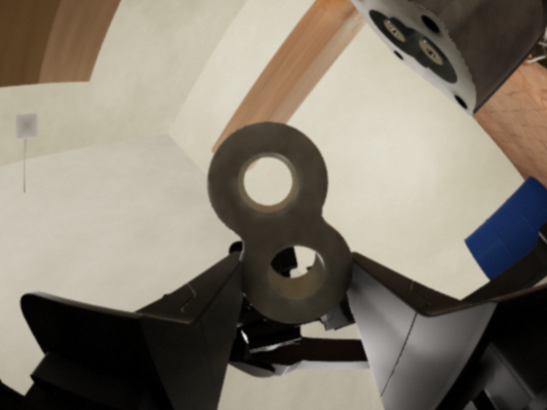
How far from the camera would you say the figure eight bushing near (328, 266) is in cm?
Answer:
9.5 cm
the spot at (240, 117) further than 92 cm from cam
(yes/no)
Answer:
yes
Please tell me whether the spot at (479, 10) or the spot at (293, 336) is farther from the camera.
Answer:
the spot at (293, 336)
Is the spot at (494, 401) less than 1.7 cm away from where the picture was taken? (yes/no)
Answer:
no
